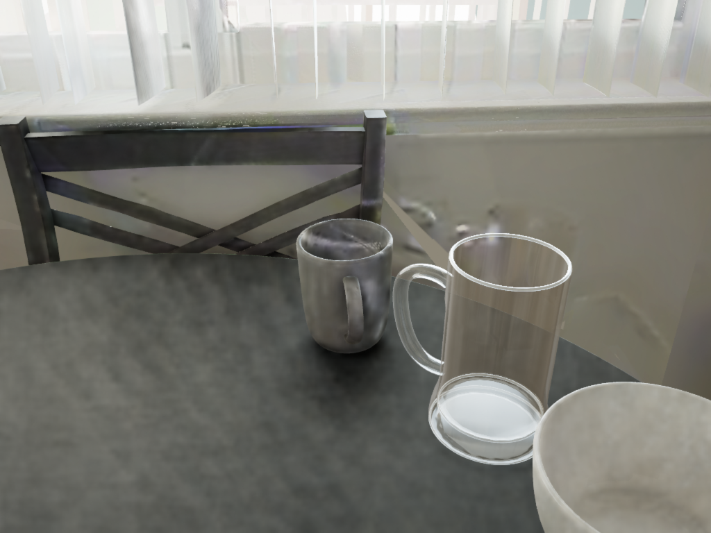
Operator: Is the chair near 316,146 or is pixel 390,433 the farther one from the camera?
Robot: chair near 316,146
Operator: Estimate the camera's range to the clear glass mug near 506,277. Give it in cm. Digits only.
Robot: 55.7
Operator: Ranking the grey mug near 357,248 and pixel 106,267 by distance from the camera, which comes out farther?
Robot: pixel 106,267
Operator: Estimate the camera's range to pixel 147,379. Give it in cm. Digits only.
Robot: 62.8
Operator: Estimate the camera's range to pixel 156,136. Give it in cm. Digits only.
Robot: 89.7
Operator: what is distance of pixel 50,348 to the camera
Give it in cm. Digits only.
Robot: 66.8
